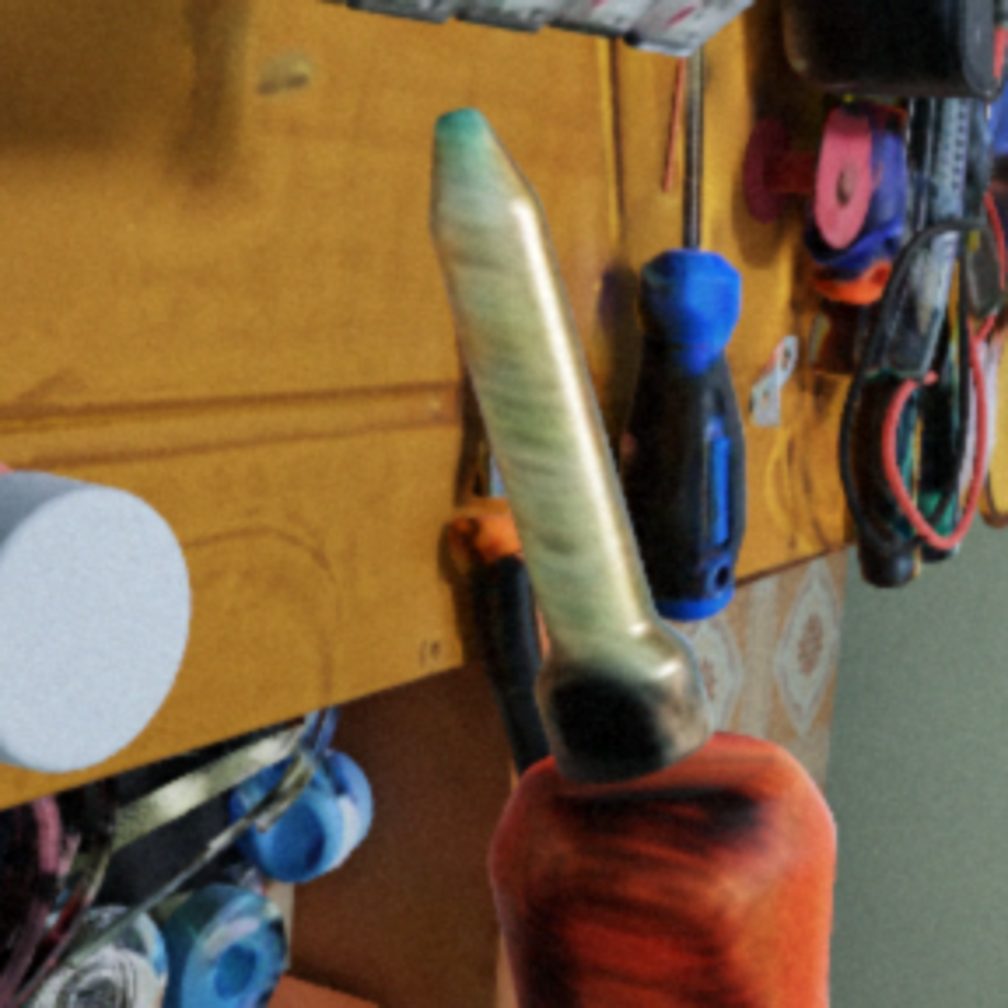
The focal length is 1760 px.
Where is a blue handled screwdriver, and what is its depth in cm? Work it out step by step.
Position in the image: (701, 533)
Opposite edges: (682, 91), (682, 622)
Span in the image = 622 - 91 = 531 px
Physical span: about 14.2 cm
Distance from the camera = focal length * physical span / span in the image = 1760 * 14.2 / 531 = 47.1 cm
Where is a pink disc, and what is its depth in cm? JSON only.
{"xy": [848, 187], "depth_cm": 53.2}
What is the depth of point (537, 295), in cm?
11.9
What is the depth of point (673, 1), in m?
0.285
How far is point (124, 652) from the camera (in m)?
0.208
